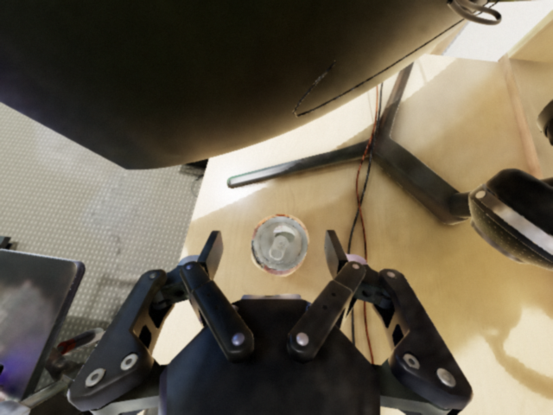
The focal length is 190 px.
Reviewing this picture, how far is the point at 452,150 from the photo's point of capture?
14.36 inches

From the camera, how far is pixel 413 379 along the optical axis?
6.9 centimetres

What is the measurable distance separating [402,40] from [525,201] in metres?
0.167

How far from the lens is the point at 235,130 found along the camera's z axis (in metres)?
0.176

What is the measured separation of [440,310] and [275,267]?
0.903ft

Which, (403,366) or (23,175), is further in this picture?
(23,175)

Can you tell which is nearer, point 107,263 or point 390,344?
point 390,344

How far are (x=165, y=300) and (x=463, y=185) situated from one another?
469 mm

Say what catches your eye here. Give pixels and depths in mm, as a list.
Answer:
- orange can (272, 245): 194 mm

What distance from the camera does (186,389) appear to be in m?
0.068

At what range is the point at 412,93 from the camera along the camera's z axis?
1.332 feet

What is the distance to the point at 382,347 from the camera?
10.60 inches

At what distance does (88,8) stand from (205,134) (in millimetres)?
96

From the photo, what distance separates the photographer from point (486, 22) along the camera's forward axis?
6.39 inches

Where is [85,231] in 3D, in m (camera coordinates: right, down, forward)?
(-1.075, 0.133, 1.084)

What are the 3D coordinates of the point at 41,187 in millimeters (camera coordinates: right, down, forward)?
(-1413, -122, 1158)

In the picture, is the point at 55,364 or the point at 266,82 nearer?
the point at 266,82

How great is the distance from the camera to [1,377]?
277 millimetres
